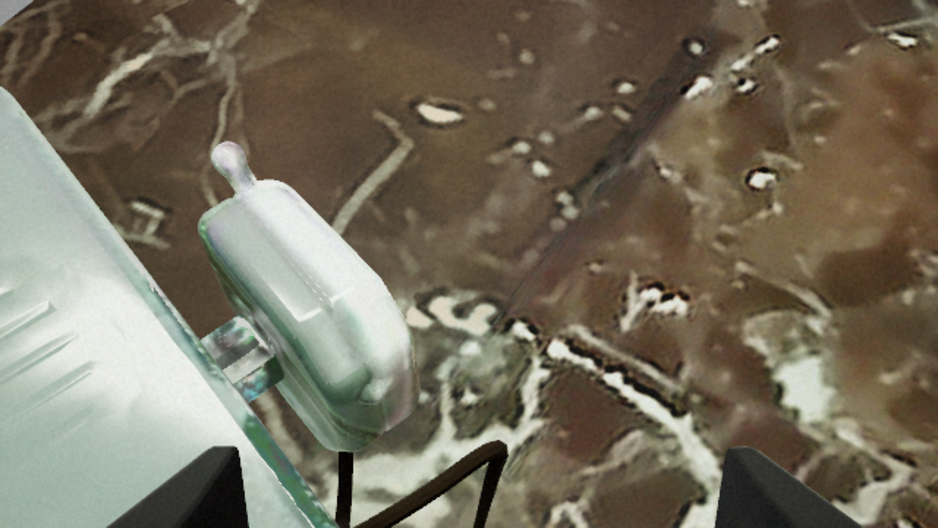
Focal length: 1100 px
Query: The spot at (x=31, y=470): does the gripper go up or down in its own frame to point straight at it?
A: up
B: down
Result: B
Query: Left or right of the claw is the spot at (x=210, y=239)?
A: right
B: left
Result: B
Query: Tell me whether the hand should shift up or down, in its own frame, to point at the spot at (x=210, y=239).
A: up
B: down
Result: B
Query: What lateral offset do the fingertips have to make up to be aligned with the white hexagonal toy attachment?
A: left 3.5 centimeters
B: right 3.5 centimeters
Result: A
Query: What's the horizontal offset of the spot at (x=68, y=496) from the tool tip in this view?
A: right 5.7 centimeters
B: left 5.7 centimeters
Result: B
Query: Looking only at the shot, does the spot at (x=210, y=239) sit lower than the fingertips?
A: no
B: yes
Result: A
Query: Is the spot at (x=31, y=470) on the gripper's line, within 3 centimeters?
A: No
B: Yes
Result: A
